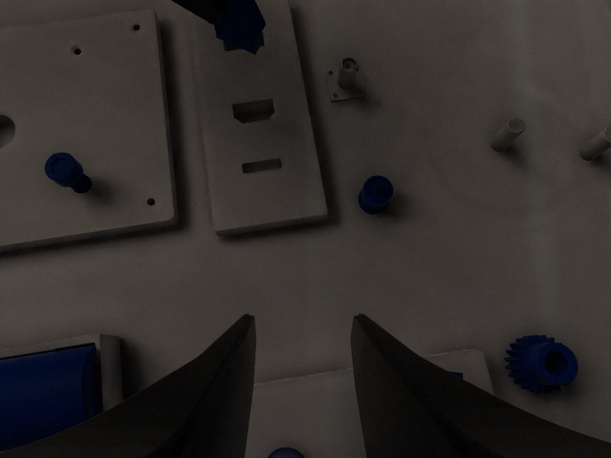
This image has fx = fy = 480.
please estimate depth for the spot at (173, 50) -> 9.3 inches
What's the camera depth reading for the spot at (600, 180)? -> 8.7 inches
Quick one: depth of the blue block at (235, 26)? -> 7.3 inches
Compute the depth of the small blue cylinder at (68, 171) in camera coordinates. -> 7.4 inches
